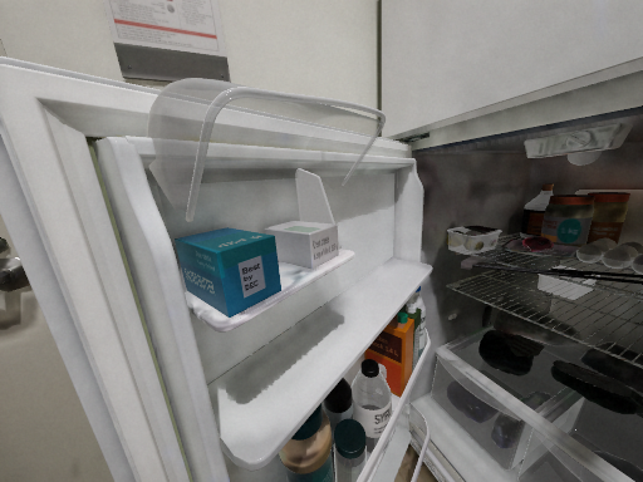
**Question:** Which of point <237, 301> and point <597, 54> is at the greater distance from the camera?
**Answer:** Point <597, 54>

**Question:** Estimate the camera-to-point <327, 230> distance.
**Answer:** 28.8 centimeters

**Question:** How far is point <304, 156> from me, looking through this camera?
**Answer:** 30.1 centimeters

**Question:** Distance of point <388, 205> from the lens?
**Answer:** 63.6 centimeters

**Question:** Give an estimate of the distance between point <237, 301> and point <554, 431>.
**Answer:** 95.6 centimeters

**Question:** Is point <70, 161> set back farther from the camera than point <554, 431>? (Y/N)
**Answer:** N

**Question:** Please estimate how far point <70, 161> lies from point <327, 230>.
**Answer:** 23.0 centimeters

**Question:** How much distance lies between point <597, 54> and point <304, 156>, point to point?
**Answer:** 40.6 centimeters

